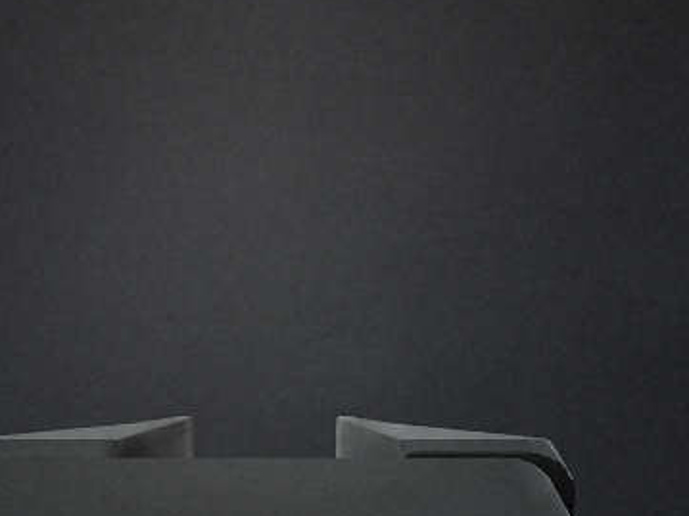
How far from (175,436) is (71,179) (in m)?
0.164

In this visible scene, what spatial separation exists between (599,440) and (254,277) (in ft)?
0.362

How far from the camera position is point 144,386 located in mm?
301

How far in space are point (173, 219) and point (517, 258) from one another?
0.103 metres

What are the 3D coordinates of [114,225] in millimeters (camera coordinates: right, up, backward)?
(-70, 10, -310)

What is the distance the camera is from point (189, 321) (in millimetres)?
305

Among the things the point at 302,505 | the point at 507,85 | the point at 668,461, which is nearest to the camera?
the point at 302,505

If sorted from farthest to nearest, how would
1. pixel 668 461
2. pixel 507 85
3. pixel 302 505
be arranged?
pixel 507 85 > pixel 668 461 > pixel 302 505

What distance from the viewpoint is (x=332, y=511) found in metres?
0.111

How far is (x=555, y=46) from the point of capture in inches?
12.82

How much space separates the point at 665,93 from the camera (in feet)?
1.062

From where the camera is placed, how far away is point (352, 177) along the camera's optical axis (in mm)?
316

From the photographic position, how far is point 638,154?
12.58 inches

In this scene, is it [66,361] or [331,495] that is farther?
[66,361]

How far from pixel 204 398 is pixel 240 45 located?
0.110 metres

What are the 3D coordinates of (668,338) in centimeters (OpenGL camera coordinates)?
(9.4, -2.3, -30.9)

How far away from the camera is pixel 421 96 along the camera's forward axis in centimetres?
32.1

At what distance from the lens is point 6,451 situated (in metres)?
0.118

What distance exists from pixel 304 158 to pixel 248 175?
0.018m

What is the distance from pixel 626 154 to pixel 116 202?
6.09 inches

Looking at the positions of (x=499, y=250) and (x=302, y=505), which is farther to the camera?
(x=499, y=250)

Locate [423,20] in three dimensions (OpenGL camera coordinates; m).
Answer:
(0.024, 0.074, -0.326)

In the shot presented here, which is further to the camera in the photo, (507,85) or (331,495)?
(507,85)
